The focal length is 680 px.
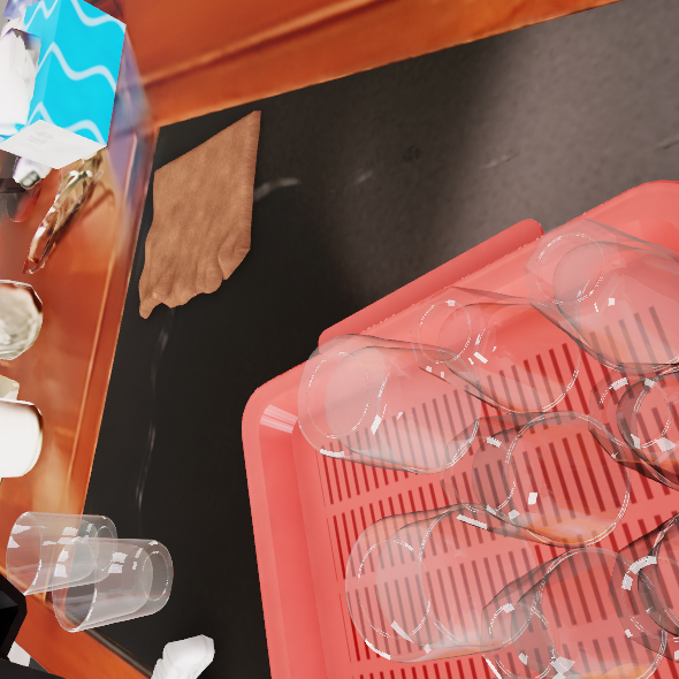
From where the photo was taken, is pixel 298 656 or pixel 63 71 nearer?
pixel 298 656

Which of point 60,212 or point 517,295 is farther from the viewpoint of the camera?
point 60,212

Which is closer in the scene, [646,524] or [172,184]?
[646,524]

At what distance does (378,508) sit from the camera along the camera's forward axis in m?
0.309

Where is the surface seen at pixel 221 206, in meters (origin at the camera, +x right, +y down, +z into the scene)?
(-0.084, -0.095, 0.489)

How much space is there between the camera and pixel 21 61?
0.612m

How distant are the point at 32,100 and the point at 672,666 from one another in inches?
25.06

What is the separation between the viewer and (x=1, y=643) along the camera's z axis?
1.083 feet

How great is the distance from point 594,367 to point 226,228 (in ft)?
0.989

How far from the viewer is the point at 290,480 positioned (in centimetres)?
34.3

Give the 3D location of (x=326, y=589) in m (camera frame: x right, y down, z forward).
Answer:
(-0.006, 0.117, 0.322)

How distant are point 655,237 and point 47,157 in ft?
2.005

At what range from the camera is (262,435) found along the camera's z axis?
347mm

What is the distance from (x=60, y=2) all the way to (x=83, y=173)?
0.154m

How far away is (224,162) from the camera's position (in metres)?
0.492

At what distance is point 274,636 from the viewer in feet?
1.029

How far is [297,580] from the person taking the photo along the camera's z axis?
1.061 feet
